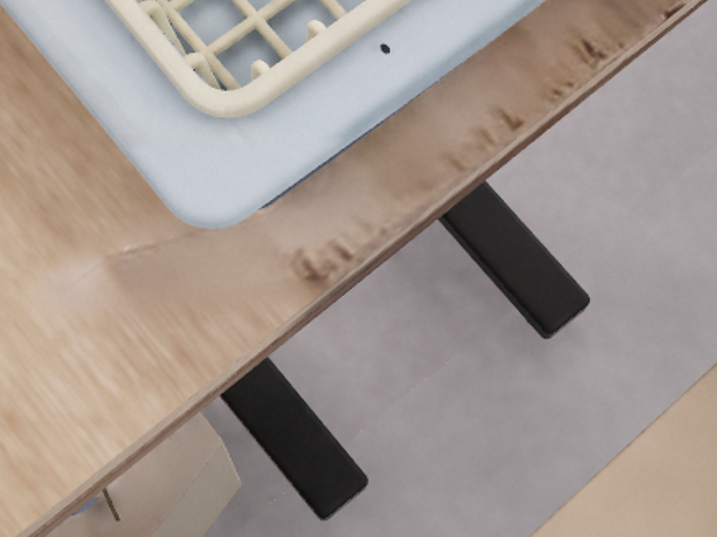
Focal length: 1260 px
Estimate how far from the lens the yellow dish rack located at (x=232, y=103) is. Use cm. 42.8 cm
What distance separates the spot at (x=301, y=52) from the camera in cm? 43.5 cm
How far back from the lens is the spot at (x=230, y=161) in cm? 43.0 cm
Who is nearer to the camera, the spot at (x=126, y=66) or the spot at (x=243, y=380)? the spot at (x=126, y=66)
